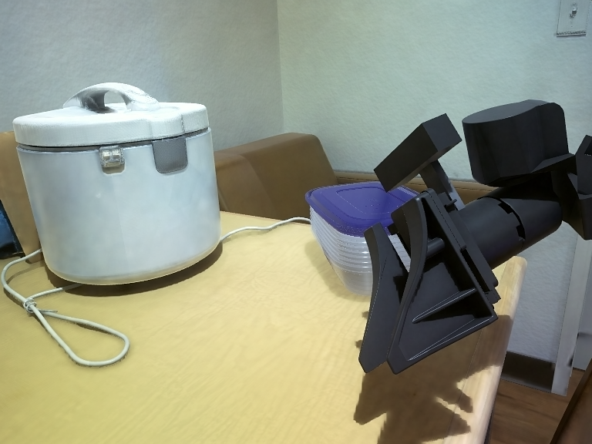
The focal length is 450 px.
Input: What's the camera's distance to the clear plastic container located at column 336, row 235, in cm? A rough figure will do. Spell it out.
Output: Fifty-six centimetres
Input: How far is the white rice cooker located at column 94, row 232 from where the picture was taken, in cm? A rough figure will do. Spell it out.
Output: Fifty-eight centimetres
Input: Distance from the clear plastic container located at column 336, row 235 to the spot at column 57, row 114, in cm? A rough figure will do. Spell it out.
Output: Forty-three centimetres
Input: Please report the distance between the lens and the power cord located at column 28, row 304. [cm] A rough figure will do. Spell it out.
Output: Fifty-eight centimetres
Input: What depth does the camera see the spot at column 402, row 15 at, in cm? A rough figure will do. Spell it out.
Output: One hundred thirty-nine centimetres
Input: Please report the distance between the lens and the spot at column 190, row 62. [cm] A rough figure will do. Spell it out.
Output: One hundred twenty-eight centimetres
